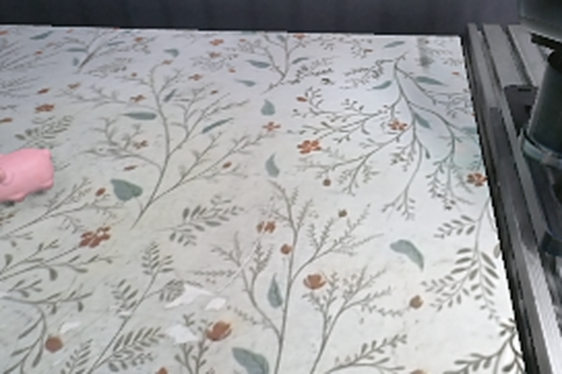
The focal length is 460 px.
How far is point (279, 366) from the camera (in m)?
0.219
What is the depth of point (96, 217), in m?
0.301
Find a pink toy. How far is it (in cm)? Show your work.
Position in the image: (27, 164)
Edge pixels: (13, 151), (13, 200)
Apparent size = 200 - 151 = 49 px
Physical size ~ 3.2 cm
Depth = focal length * physical size / apparent size = 460 * 3.2 / 49 = 30.0 cm
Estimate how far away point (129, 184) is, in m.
0.328
